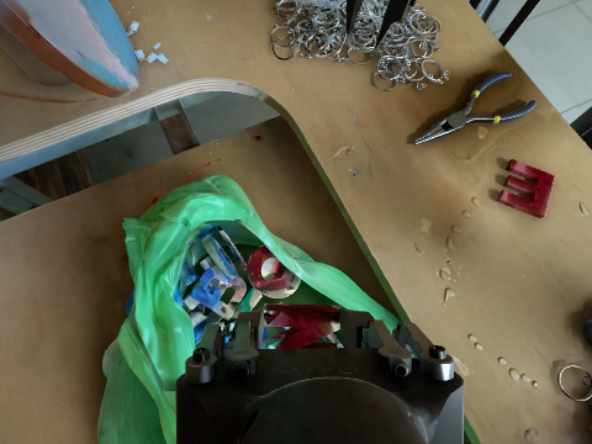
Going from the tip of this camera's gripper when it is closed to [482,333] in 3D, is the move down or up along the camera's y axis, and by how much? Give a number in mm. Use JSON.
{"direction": "down", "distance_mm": 27}

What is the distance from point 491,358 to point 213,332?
230 mm

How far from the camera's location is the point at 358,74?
1.120 ft

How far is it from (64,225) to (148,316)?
189 millimetres

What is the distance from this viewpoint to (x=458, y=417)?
107 millimetres

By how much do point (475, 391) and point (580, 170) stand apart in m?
0.221

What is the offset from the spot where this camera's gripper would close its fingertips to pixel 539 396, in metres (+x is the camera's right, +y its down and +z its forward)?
(0.177, 0.069, 0.030)

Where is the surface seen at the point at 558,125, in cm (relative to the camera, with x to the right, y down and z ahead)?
(24.8, -9.2, 33.3)

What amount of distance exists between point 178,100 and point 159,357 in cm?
29.9

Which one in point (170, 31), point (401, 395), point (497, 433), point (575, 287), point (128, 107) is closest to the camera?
point (401, 395)

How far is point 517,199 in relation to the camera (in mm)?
299

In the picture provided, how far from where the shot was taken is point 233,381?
0.109 metres

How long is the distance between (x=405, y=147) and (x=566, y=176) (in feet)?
0.481

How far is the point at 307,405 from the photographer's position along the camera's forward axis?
75 mm

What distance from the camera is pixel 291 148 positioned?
38.3 centimetres

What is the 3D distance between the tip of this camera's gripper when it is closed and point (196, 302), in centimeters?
12.4

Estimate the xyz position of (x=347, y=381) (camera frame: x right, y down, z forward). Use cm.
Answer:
(1.2, 3.9, 8.5)

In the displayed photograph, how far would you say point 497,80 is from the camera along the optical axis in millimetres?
338

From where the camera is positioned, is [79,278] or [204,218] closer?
[204,218]

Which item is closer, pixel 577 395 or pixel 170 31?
pixel 577 395

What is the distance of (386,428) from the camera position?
0.068m

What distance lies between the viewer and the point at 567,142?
1.073 feet

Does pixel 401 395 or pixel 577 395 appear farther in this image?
pixel 577 395

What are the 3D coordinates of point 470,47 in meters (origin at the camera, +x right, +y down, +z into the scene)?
(0.178, -0.179, 0.357)

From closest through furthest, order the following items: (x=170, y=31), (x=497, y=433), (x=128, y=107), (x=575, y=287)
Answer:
1. (x=497, y=433)
2. (x=575, y=287)
3. (x=128, y=107)
4. (x=170, y=31)

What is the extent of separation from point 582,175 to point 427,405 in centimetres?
32.4

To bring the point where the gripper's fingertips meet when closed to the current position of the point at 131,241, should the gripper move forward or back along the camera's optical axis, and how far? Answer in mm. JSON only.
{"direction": "forward", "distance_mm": 22}
